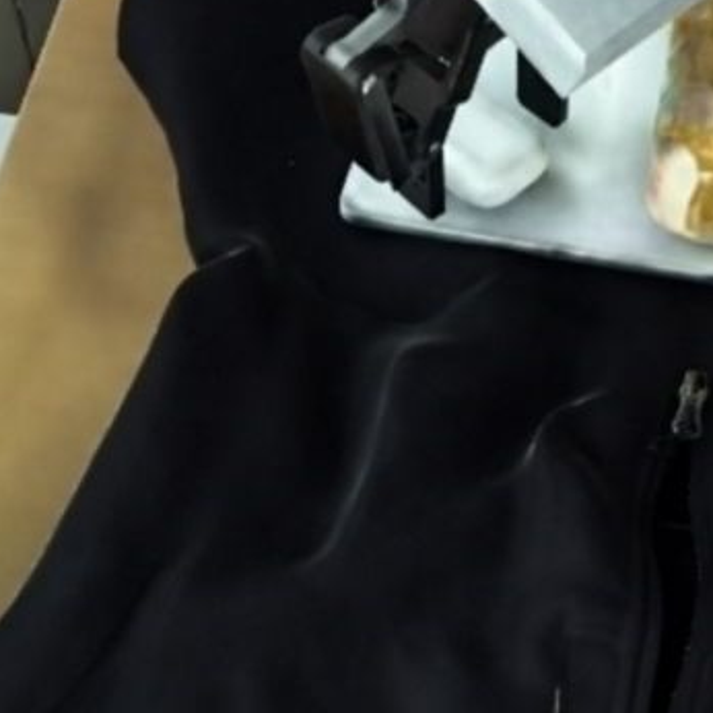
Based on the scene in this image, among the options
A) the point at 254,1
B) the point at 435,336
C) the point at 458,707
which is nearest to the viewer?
the point at 458,707

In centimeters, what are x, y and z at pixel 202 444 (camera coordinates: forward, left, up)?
(67.9, 5.1, -2.9)

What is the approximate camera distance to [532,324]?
2.386 ft

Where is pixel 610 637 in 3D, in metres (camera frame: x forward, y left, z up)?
(0.643, -0.081, -0.090)

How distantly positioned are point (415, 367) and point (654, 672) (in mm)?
139

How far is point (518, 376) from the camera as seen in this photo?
2.355 feet

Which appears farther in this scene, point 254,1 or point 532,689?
point 254,1

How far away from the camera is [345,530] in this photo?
2.184 feet

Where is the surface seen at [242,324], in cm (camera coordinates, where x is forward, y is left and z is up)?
(70.4, 4.0, 1.1)

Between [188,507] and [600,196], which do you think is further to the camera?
[600,196]

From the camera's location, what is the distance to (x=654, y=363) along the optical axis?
28.38 inches

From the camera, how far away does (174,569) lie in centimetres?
65.6

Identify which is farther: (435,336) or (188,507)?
(435,336)

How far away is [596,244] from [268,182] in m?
0.13

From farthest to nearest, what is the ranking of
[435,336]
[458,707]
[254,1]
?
[254,1], [435,336], [458,707]

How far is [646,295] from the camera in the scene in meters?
0.74

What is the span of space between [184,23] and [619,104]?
0.17m

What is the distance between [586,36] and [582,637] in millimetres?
201

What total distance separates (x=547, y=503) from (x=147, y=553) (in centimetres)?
13.2

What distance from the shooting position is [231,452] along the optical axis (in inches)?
26.88

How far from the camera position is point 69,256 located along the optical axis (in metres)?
0.78

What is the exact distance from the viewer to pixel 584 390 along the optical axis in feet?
2.37

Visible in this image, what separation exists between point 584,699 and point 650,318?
159 mm
